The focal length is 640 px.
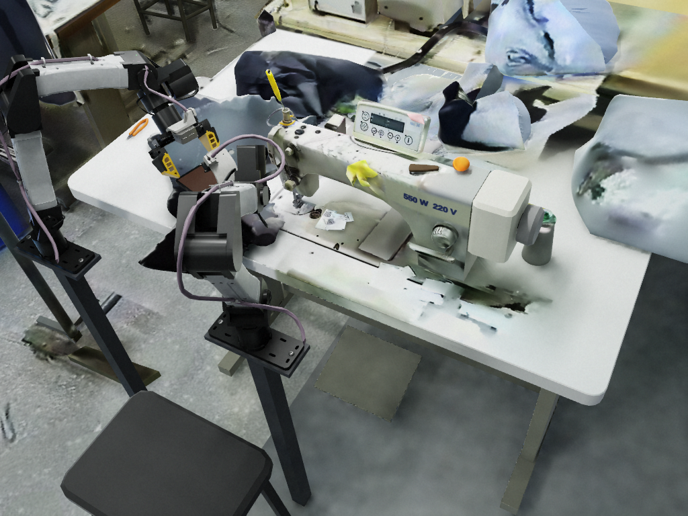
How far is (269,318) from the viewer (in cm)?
123.7

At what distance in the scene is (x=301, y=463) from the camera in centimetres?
173.6

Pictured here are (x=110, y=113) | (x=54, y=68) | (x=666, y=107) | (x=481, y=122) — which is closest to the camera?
(x=54, y=68)

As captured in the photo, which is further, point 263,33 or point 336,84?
point 263,33

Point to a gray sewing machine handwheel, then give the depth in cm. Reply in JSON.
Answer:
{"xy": [533, 224], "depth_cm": 119.9}

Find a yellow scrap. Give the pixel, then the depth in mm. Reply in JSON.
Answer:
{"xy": [361, 166], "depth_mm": 1295}

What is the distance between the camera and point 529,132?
168.9 centimetres

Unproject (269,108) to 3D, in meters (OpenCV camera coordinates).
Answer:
(-0.205, -0.413, 1.759)

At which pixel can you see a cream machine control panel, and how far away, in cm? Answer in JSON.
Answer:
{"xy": [371, 115], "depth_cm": 131.4}

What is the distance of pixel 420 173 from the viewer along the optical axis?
4.153 feet

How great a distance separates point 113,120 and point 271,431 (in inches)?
75.78

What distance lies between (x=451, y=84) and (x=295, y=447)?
3.330ft

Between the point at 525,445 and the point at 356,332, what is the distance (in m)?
0.650

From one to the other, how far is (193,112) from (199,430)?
73.3 centimetres

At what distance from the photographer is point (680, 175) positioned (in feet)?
4.591

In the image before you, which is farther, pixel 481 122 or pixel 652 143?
pixel 481 122

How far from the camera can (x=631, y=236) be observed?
1.394m

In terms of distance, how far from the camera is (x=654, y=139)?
4.689 feet

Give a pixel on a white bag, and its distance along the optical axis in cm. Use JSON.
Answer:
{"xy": [501, 112], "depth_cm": 161.6}

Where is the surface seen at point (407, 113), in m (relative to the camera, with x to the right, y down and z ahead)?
(0.126, -0.286, 1.264)

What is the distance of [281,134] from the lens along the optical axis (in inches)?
53.80
